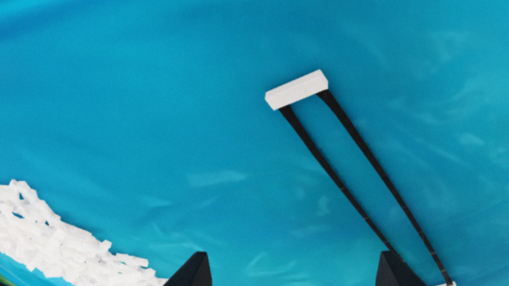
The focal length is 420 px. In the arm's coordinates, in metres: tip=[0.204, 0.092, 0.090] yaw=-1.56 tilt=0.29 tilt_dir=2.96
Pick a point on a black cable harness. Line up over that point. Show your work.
Black cable harness: pixel (290, 117)
Going straight down, the gripper lands at: (305, 55)
Error right in the picture ≈ -0.007 m
Error up in the picture ≈ -0.035 m
Picture right, in the arm's axes = (cos(yaw), sin(yaw)) = (cos(-1.56), sin(-1.56)) = (0.011, -1.000)
Picture up, in the arm's axes = (-sin(yaw), cos(yaw)) = (1.000, 0.011)
Move = error right · picture right + error up · picture up = -0.007 · (0.011, -1.000) + (-0.035) · (1.000, 0.011) = (-0.035, 0.007) m
New position = tip + move = (0.204, 0.092) + (-0.035, 0.007) = (0.169, 0.099) m
Distance to move = √((-0.035)² + 0.007²) = 0.036 m
Lined up before the move (within 0.02 m)? 0.036 ≥ 0.02, so no
